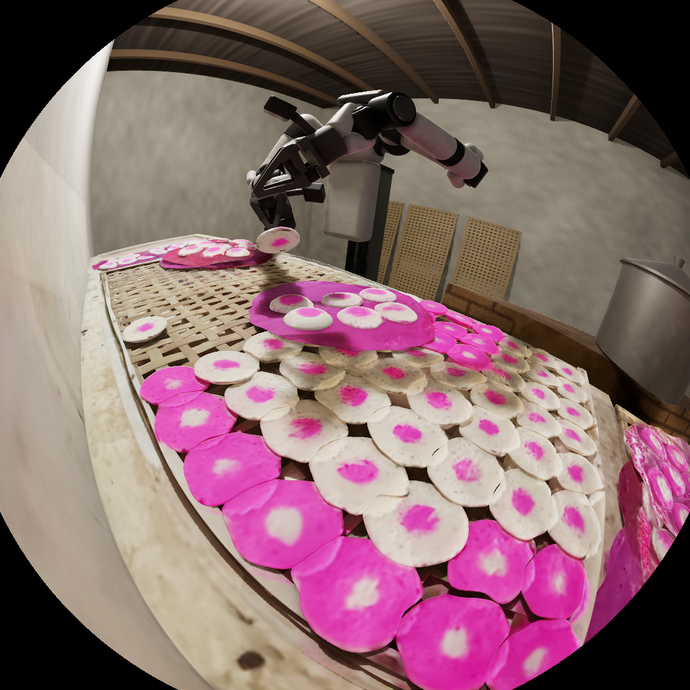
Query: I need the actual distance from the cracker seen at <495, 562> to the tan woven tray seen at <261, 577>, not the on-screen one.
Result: 16.7 centimeters
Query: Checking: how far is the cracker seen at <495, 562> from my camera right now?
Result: 12.7 centimeters
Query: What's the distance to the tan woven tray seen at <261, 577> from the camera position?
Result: 11.4 centimeters
